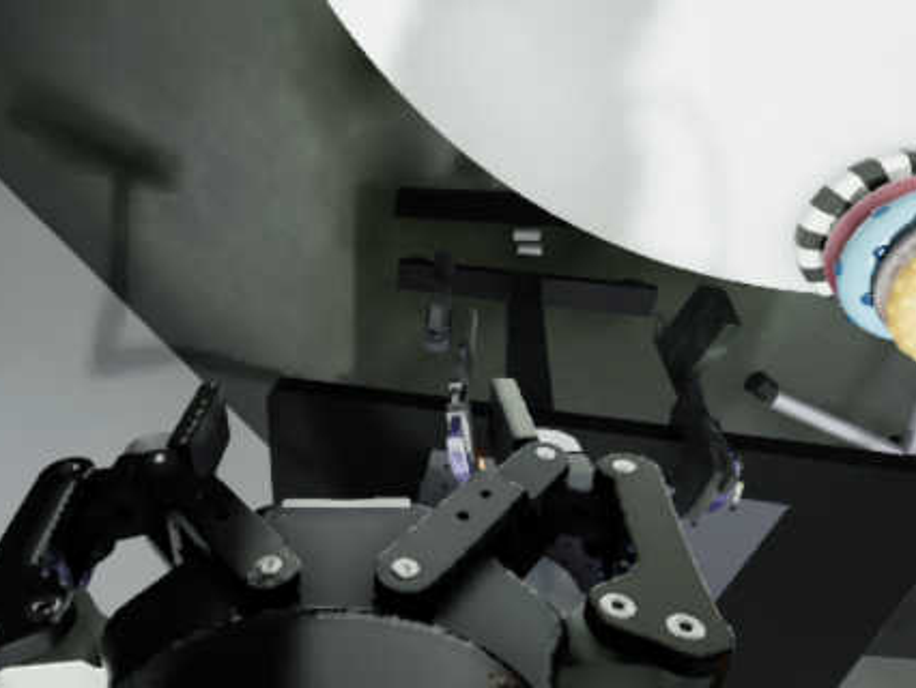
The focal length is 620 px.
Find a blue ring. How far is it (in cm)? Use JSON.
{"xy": [850, 265], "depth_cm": 35.9}
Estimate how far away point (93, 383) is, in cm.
157.6
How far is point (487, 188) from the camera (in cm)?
144.6
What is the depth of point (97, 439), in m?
1.50
